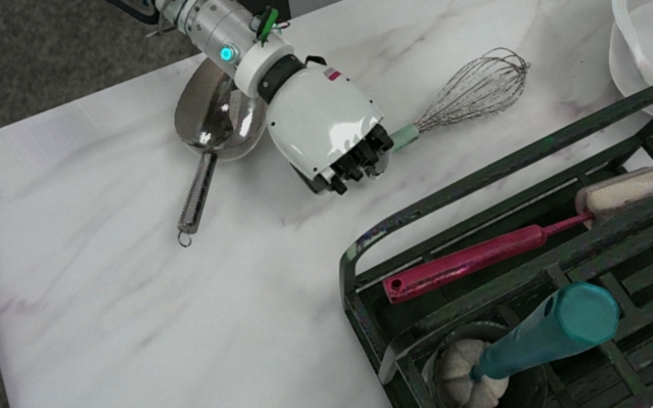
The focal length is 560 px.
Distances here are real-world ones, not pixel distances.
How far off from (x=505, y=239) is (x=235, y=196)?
0.30 m

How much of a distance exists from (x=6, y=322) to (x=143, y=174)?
0.21 meters

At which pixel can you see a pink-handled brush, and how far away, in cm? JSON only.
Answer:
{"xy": [605, 194], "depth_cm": 49.6}

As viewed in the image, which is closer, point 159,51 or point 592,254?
point 592,254

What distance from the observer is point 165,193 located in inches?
25.73

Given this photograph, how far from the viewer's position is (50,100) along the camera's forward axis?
61.22 inches

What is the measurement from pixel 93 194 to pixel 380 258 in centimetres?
34.0

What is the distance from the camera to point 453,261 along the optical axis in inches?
19.61

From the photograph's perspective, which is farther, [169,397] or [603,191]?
[169,397]

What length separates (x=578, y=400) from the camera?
38.8cm

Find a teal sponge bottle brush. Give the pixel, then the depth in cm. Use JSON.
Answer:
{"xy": [587, 304], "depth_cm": 20.6}

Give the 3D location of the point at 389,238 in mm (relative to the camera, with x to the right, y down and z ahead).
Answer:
(70, 38, 621)

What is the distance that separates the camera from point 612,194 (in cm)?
49.4

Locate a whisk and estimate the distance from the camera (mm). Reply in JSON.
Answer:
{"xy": [407, 131], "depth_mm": 618}

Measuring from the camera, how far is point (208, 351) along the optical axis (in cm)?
58.3

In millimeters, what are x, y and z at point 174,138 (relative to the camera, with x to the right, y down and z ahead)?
(-184, -79, 681)

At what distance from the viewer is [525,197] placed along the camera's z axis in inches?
21.30

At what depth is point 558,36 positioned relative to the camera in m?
0.71

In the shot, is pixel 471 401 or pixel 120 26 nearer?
pixel 471 401

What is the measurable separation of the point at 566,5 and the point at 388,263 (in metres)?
0.45

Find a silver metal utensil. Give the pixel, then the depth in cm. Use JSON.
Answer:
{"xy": [224, 112], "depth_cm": 68.9}
